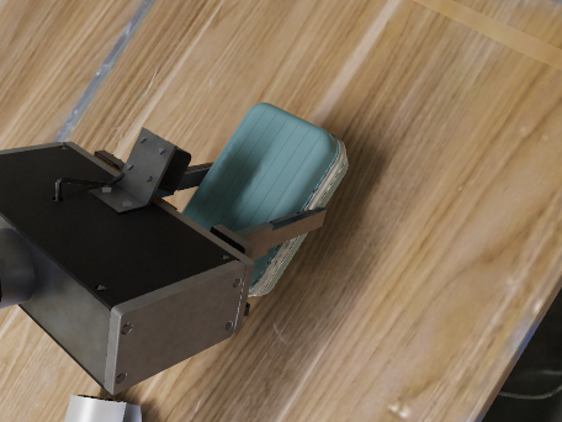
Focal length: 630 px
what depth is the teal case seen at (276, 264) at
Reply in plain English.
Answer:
In this image, the depth of the teal case seen at (276, 264) is roughly 401 millimetres.
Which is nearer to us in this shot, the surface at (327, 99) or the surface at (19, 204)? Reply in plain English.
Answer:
Of the surface at (327, 99) and the surface at (19, 204), the shallower in depth is the surface at (19, 204).
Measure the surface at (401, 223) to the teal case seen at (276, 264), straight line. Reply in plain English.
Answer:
Going straight from the surface at (401, 223) to the teal case seen at (276, 264) covers 105 millimetres.
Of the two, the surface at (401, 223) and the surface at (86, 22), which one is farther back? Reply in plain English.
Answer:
Of the two, the surface at (401, 223) and the surface at (86, 22), the farther is the surface at (86, 22).
